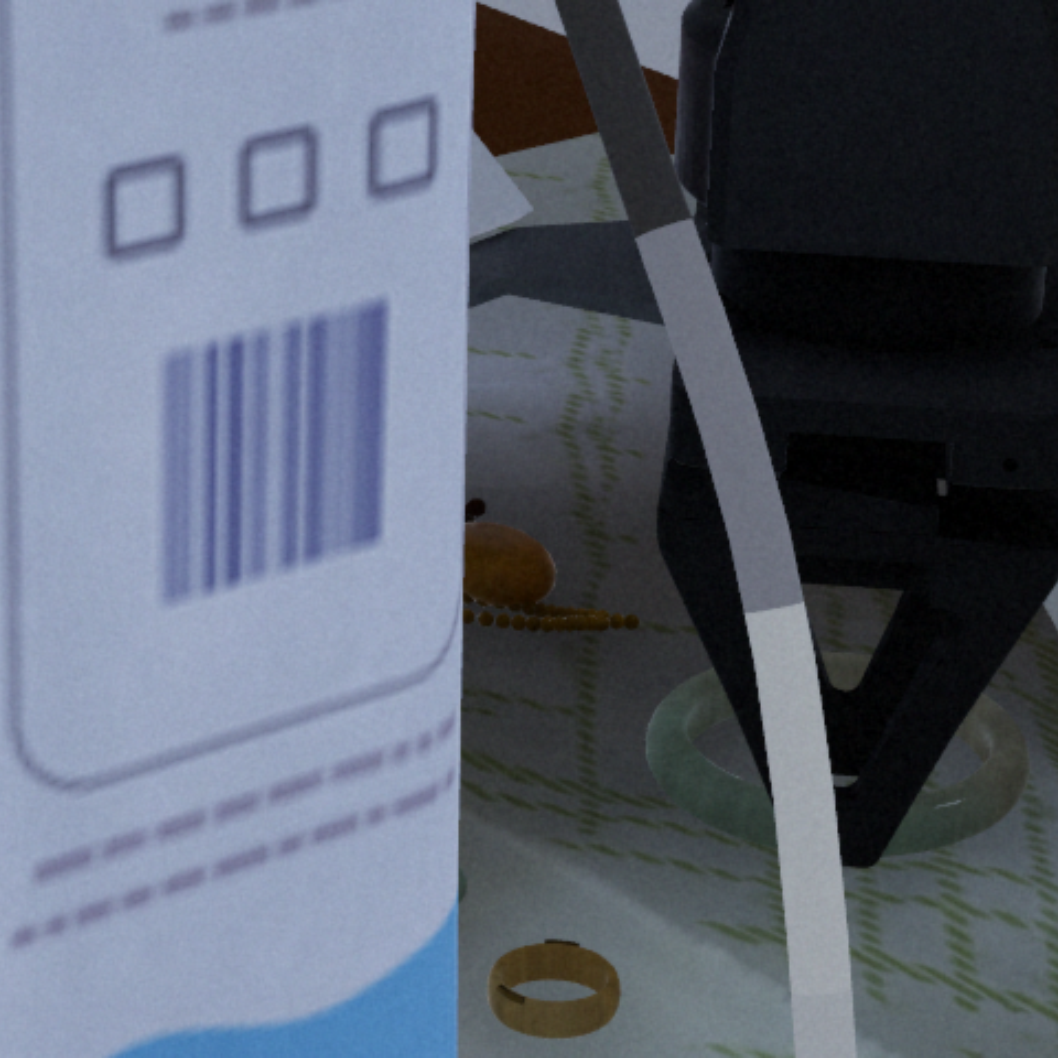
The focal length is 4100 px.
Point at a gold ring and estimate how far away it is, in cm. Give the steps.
Pixel: (600, 973)
Endpoints: (487, 988), (621, 988)
Size in the image = 621 - 487 = 134 px
Actual size ~ 2.2 cm
Distance from the camera = focal length * actual size / size in the image = 4100 * 2.2 / 134 = 67.3 cm
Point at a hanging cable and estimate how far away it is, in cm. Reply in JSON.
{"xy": [620, 122], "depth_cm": 37.3}
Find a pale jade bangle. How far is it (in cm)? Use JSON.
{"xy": [750, 801], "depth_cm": 74.2}
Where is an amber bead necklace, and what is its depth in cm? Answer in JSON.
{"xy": [490, 558], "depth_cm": 83.1}
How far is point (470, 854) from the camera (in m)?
0.745
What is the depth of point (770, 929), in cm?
71.3
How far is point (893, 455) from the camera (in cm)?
73.3
